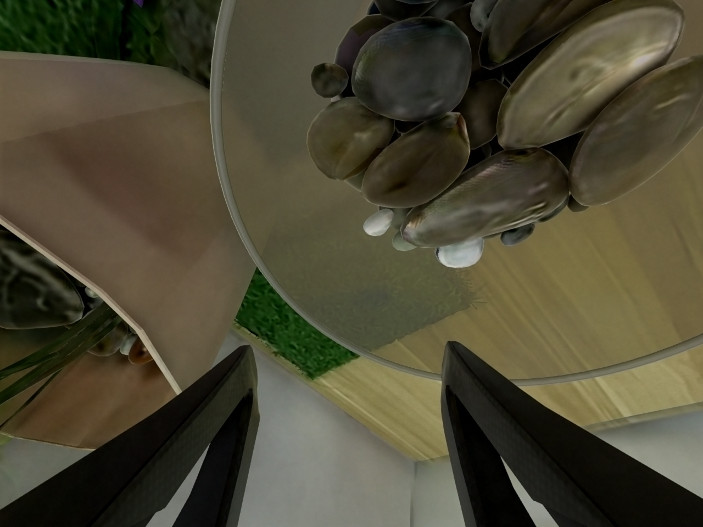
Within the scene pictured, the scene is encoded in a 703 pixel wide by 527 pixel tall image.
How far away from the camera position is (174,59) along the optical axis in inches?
8.62

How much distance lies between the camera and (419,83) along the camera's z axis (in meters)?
0.114

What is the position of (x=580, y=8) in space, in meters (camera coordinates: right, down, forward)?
(0.069, -0.077, 0.097)

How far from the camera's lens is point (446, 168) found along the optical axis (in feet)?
0.418

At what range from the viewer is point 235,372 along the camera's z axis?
80 mm

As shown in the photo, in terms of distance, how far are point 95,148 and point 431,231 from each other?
0.453ft

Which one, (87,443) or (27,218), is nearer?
(27,218)

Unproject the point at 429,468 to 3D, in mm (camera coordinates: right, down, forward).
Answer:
(121, 318, 503)

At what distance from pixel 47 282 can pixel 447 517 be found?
0.516m

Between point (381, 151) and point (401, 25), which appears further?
point (381, 151)

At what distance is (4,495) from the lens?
8.54 inches

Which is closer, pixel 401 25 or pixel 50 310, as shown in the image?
pixel 401 25

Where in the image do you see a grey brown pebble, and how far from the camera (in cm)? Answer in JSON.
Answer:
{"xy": [463, 213], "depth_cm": 14.7}

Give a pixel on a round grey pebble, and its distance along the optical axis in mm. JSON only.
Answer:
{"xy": [430, 61], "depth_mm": 111}

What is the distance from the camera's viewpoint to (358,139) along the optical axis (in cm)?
14.0

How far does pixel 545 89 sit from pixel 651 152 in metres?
0.047

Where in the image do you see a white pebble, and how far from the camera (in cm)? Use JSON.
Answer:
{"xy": [381, 222], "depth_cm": 17.7}

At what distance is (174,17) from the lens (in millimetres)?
204

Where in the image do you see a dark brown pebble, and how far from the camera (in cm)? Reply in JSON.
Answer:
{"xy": [444, 156], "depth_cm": 12.4}

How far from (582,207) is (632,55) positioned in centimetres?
7.7

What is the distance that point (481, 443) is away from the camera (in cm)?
8.2
